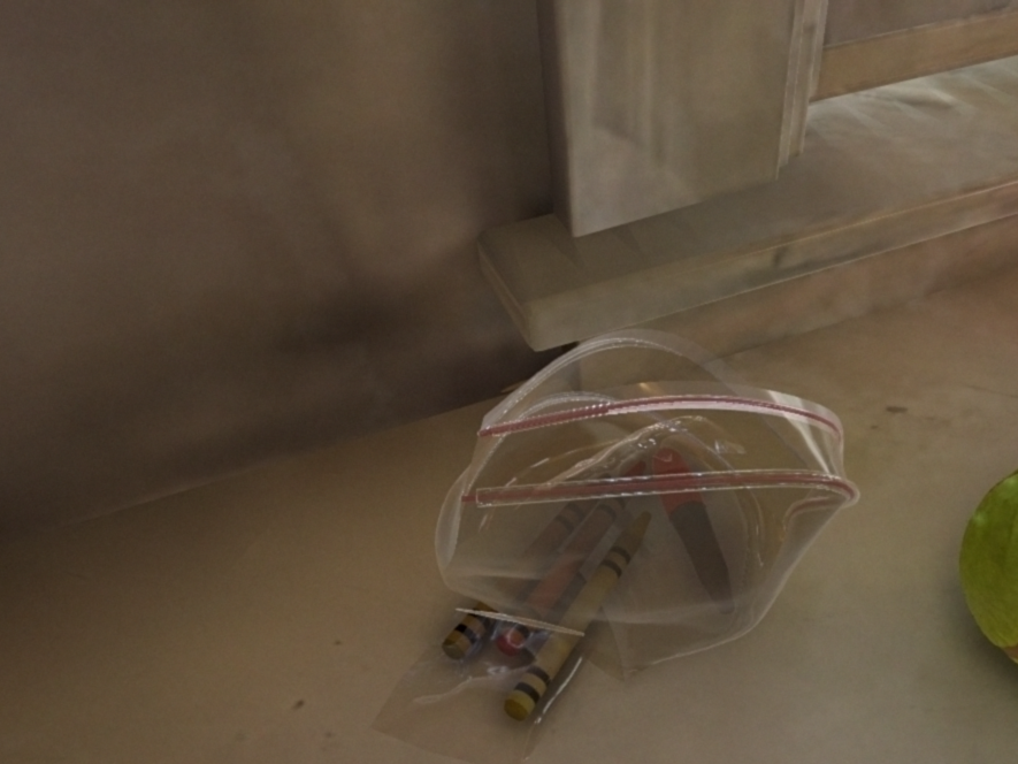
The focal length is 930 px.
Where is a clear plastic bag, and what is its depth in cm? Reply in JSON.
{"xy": [717, 475], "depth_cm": 19.7}
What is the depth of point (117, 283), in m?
0.280
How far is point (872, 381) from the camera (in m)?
0.367
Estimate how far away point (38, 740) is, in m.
0.265
